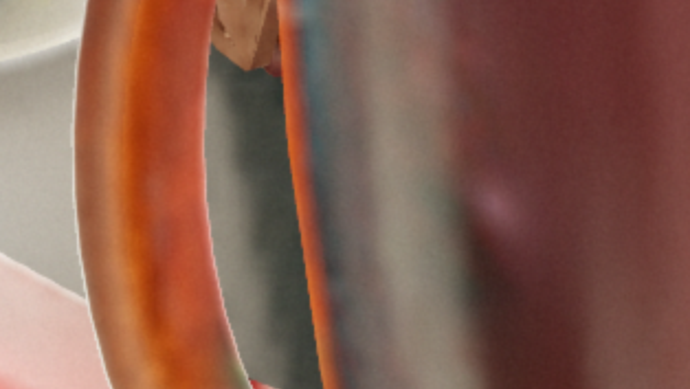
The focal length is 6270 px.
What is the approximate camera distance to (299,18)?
0.36 metres

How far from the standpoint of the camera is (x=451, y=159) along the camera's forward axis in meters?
0.34

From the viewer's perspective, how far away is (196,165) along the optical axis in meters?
0.41

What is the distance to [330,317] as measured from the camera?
36.2cm

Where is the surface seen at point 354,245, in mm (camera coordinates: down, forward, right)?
(3, 354, 1)

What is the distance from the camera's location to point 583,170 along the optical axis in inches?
13.18

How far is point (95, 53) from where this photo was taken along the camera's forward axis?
399 millimetres

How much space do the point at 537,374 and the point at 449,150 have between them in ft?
0.04

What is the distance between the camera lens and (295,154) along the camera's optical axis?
36.3 centimetres

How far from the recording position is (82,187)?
40.4cm

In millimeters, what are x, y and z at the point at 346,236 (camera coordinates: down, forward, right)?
(2, 355, 0)

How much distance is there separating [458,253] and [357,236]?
0.036ft

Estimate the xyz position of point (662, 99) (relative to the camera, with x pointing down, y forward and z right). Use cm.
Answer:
(-0.5, 33.0, 1.7)

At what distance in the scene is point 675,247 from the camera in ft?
1.09
